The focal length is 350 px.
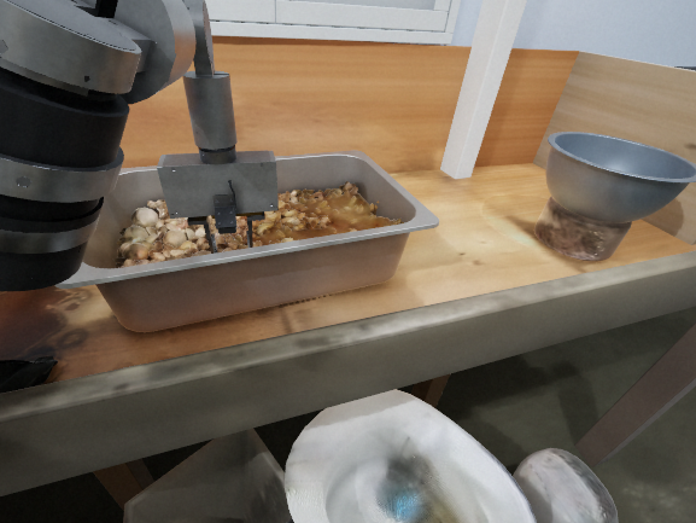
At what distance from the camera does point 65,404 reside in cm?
37.9

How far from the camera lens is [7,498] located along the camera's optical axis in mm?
1007

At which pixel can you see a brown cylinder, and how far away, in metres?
[598,244], 0.738 metres

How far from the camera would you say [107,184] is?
189mm

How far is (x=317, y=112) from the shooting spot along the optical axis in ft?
2.853

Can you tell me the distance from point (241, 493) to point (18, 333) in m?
0.684

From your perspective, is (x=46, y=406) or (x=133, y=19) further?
(x=46, y=406)

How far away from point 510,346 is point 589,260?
0.921 ft

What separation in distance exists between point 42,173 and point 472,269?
2.221ft

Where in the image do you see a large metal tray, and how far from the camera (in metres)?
(158, 304), 0.476 metres

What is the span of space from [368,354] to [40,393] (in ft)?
1.309

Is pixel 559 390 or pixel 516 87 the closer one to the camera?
pixel 516 87

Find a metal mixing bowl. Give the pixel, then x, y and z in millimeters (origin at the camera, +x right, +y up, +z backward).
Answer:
(637, 182), at (498, 135, -627)

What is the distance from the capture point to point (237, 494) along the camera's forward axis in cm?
90.3

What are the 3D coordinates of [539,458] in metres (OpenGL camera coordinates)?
(0.541, -0.557, -1.033)

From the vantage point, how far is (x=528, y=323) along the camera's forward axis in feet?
2.065

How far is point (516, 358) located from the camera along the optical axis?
63.56 inches

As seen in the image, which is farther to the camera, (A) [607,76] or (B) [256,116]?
(A) [607,76]

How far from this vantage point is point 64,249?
0.191 meters

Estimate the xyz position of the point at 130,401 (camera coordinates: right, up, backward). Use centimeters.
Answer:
(-25.6, -16.5, -40.6)
